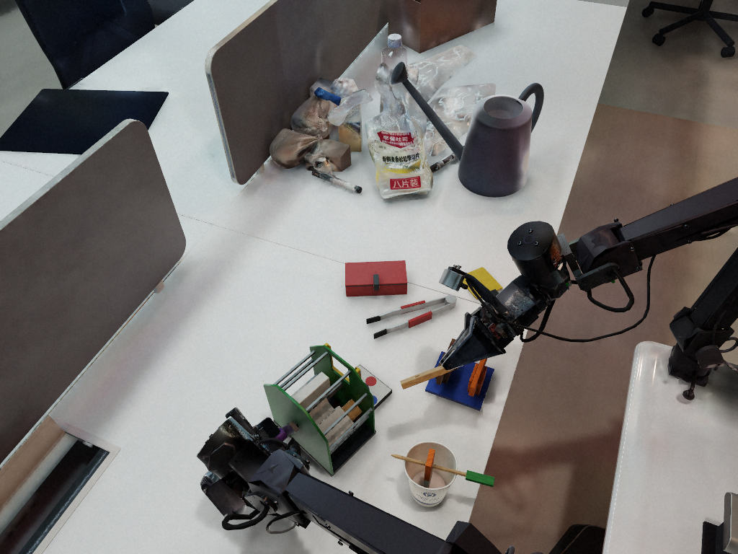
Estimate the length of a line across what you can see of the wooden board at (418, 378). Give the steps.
Real size ≈ 6.1 cm
Edges: (401, 385), (443, 369)
Size in the image = √((443 - 401)² + (385 - 369)²) = 45 px
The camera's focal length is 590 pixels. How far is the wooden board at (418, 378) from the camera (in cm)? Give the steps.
Distance from the camera = focal length · real size / size in the image = 590 · 6.1 / 45 = 80.0 cm
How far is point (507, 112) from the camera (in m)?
1.327
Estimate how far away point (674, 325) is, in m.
0.944
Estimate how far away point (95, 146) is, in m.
0.914
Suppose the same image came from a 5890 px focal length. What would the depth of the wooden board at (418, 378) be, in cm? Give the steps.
Distance from the camera = focal length · real size / size in the image = 5890 · 6.1 / 45 = 798.4 cm
